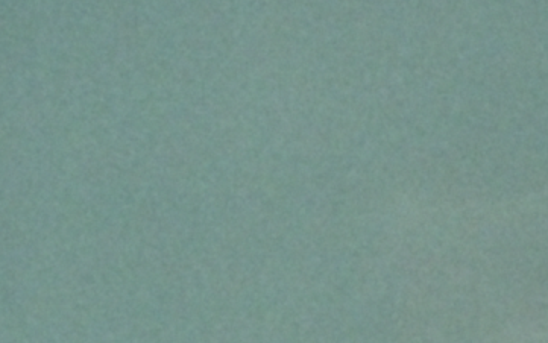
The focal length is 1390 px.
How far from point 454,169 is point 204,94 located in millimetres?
29

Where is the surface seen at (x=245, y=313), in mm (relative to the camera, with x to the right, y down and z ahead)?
(-3, 14, 134)

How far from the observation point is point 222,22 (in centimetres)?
16.0

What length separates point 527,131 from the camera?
0.14m

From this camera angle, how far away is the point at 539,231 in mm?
136

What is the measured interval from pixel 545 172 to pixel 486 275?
0.01 meters

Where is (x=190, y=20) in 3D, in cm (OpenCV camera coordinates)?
(-1.0, -1.7, 16.1)

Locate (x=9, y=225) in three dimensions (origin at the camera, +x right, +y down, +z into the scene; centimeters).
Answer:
(-2.7, 0.5, 14.4)

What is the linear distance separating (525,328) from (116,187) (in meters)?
0.04

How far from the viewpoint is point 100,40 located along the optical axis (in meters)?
0.16

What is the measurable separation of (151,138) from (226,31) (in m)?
0.02

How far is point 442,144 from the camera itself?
145 mm

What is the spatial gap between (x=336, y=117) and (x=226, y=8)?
22 mm

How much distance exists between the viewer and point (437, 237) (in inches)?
5.40

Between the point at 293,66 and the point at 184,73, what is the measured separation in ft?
0.04

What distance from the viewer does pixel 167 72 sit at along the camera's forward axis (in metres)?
0.16

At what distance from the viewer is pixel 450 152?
14.4cm

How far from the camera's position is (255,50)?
0.515 feet
